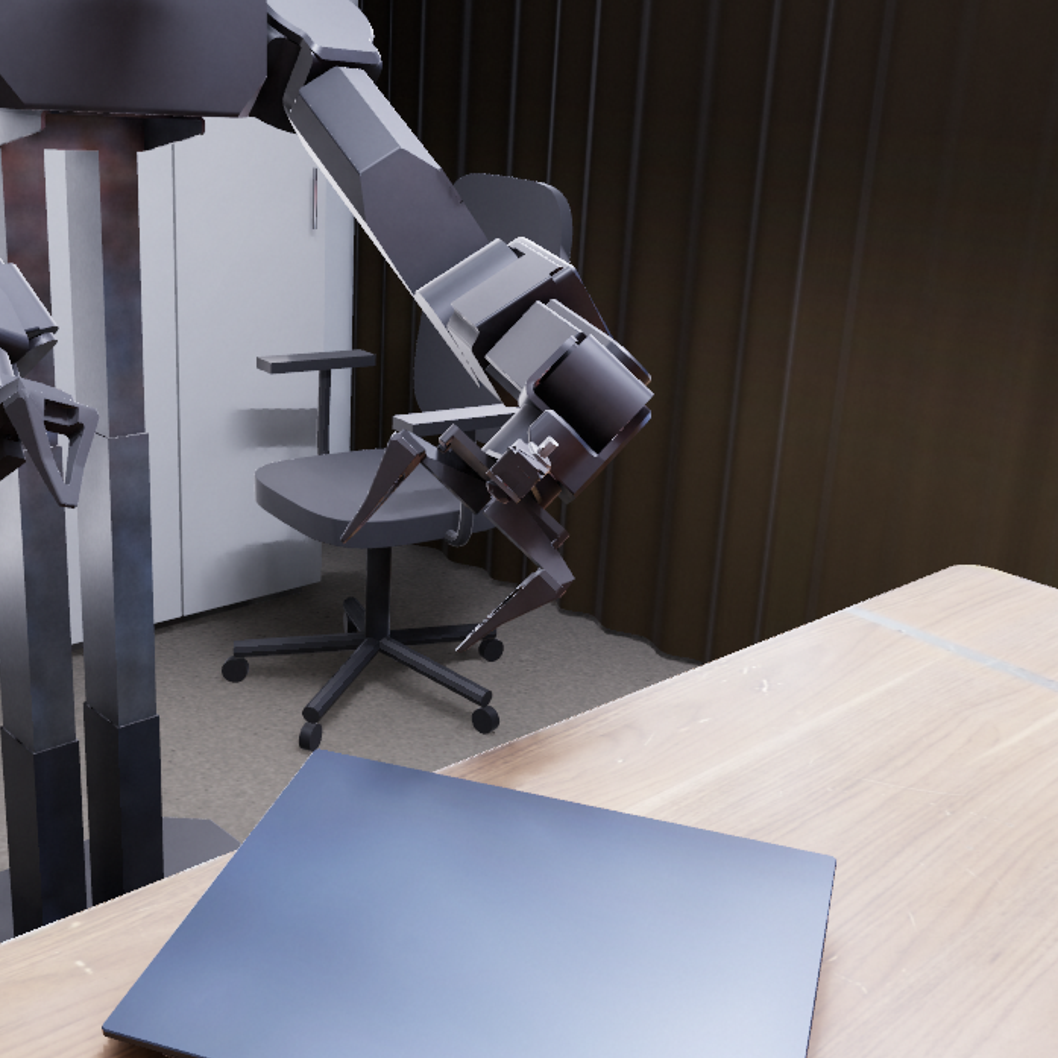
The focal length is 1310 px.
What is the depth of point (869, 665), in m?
1.04
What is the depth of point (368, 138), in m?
1.18
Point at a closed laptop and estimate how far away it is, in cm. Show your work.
Location: (369, 957)
Endpoints: (205, 891), (809, 1042)
Apparent span = √((809 − 205)² + (1042 − 891)²) = 623 px
True span ≈ 29.7 cm
Distance = focal length × true span ÷ apparent span = 1310 × 29.7 ÷ 623 = 62.5 cm
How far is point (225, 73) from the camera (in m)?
1.18
